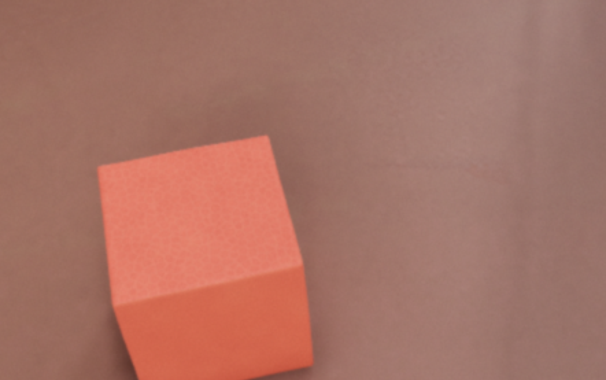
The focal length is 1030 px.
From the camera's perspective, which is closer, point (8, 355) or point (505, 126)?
point (8, 355)

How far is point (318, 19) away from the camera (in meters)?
0.50

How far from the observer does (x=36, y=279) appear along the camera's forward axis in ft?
1.33

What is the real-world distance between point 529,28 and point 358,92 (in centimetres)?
9.3

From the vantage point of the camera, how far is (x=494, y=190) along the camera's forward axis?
422mm

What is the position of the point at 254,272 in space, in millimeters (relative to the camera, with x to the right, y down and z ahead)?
(-15, 26, 325)

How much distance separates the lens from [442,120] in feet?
1.48

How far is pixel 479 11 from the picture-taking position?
499mm

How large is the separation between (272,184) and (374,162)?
0.316 feet

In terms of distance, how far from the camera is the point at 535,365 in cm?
36.6

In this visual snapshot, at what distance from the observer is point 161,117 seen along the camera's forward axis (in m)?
0.46

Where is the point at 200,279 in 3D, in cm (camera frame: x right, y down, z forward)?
(-3.2, 2.8, 32.5)

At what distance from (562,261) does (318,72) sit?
148mm

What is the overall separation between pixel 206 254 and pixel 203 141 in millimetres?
127

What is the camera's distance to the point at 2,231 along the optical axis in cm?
42.3

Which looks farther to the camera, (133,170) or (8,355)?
(8,355)
